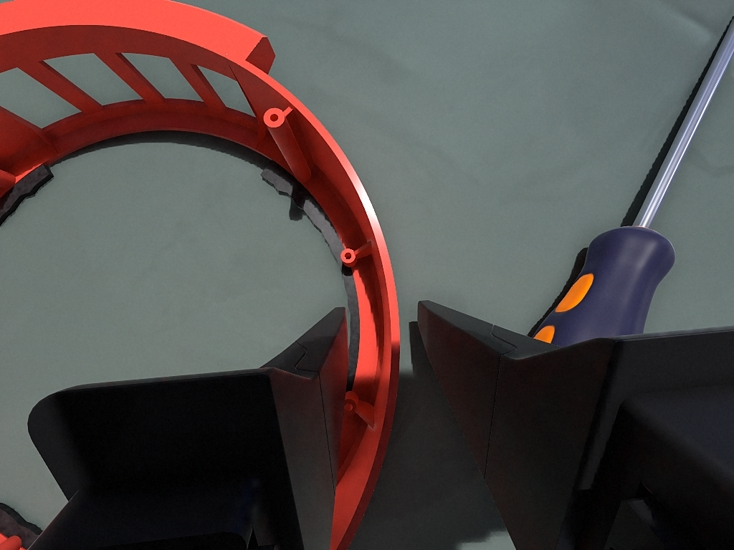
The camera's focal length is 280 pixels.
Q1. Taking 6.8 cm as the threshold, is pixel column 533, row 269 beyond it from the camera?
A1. yes

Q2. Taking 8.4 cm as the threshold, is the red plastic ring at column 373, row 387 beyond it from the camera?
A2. yes

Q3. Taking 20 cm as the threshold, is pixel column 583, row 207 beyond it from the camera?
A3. no

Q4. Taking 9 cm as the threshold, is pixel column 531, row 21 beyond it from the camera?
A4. yes

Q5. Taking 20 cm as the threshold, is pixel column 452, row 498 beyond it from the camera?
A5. no

